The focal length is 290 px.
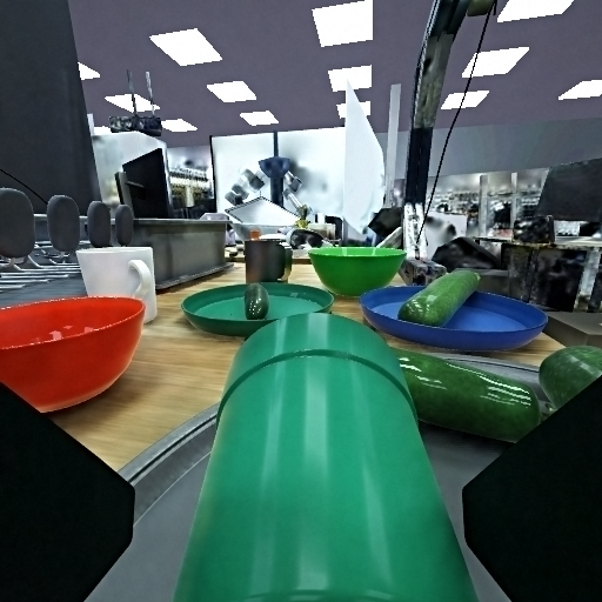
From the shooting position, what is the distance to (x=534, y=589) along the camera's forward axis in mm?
47

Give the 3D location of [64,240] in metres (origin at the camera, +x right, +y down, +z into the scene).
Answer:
(-0.247, -0.063, 0.305)

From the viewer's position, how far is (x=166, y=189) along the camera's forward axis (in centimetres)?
130.2

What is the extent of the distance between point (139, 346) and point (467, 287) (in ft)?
1.178

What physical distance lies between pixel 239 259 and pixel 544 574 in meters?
1.121

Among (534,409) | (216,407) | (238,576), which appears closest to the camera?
(238,576)

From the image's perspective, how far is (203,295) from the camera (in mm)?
403

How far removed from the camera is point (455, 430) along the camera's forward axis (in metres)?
0.157

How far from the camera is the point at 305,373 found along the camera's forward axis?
8.2cm

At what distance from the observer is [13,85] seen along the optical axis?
1206 mm

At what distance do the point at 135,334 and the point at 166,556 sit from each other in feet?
0.443

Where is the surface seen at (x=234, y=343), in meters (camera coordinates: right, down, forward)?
(-0.064, 0.041, 0.280)

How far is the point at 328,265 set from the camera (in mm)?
424

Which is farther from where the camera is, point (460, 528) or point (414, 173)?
point (414, 173)

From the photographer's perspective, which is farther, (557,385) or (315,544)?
(557,385)

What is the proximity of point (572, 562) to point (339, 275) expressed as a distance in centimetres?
39.1

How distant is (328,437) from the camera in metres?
0.063
